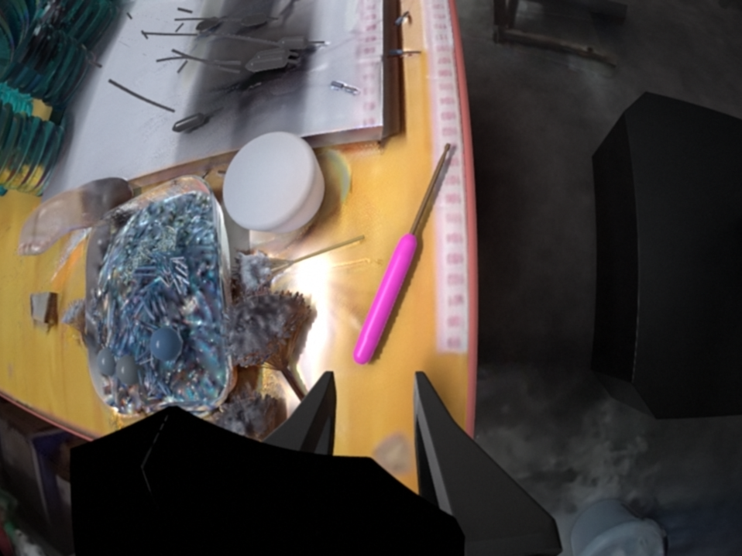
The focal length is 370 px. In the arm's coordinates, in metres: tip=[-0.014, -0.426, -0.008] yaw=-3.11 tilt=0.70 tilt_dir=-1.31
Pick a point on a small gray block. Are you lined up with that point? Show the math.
Small gray block: at (40, 309)
Going straight down, the gripper lands at: (398, 367)
Gap right in the image ≈ -0.312 m
Gap up in the image ≈ 0.027 m
Image right, in the arm's axes = (cos(yaw), sin(yaw)) = (cos(-3.11), sin(-3.11)) = (-1.000, -0.032)
Image up, in the arm's axes = (-sin(yaw), cos(yaw)) = (0.032, -1.000)
Move = gap right × image right + gap up × image up = -0.312 × (-1.000, -0.032) + 0.027 × (0.032, -1.000) = (0.313, -0.017) m
New position = tip + move = (-0.014, -0.426) + (0.313, -0.017) = (0.299, -0.443) m
Distance to move = √(0.313² + (-0.017)²) = 0.313 m
Lined up (within 0.02 m)? 0.313 ≥ 0.02, so no
